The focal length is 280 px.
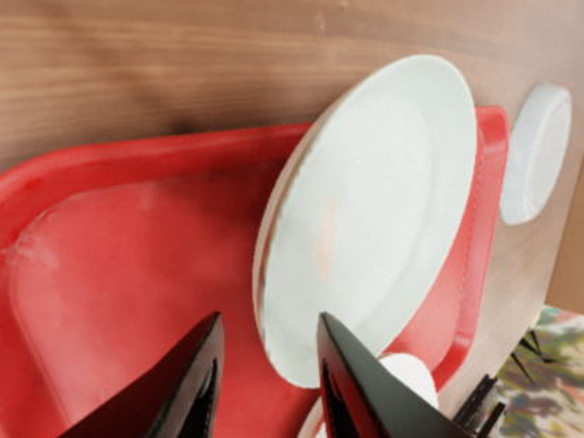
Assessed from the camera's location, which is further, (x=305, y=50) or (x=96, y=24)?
(x=305, y=50)

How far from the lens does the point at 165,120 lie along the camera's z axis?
0.347 feet

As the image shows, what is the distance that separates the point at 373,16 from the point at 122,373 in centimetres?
22.4

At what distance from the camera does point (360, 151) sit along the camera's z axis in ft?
0.498

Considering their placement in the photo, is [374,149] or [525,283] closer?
[374,149]

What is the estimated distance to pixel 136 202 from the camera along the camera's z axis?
3.92 inches

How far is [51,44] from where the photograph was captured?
0.264ft

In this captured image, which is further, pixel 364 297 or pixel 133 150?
pixel 364 297

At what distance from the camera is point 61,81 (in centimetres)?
8.3

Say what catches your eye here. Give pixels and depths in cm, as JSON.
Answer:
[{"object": "plate", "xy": [529, 144], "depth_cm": 35.9}]

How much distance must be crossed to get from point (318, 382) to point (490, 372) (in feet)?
1.900

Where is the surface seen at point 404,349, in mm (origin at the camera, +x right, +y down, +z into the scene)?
(107, 132, 283)

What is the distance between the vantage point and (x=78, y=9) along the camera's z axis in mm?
84

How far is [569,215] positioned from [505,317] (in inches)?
13.93

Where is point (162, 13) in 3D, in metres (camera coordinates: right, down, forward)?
(-0.048, -0.072, 0.101)

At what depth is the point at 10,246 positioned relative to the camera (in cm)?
7.4

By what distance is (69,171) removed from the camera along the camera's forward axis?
74mm

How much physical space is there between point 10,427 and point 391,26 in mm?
257
